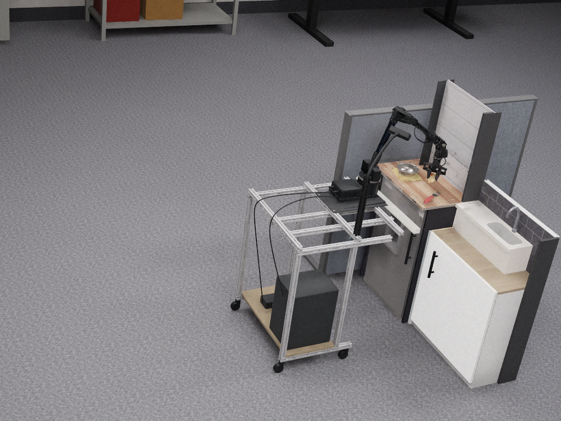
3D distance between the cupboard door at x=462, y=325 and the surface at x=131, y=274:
1.5 m
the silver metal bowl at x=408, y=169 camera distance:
4.3 m
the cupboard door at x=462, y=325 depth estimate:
4.0 m
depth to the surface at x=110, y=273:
4.4 m
